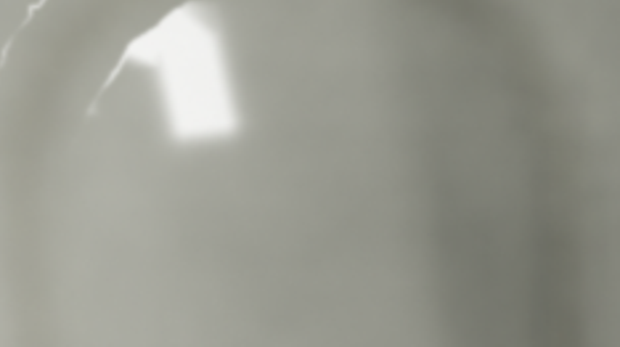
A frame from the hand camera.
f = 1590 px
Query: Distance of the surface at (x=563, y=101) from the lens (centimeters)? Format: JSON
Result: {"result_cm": 15}
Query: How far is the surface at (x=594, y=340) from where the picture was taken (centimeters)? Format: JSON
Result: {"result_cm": 15}
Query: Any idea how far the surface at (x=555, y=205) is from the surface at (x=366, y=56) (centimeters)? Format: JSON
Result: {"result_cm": 2}
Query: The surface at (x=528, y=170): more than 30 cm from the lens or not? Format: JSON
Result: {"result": false}
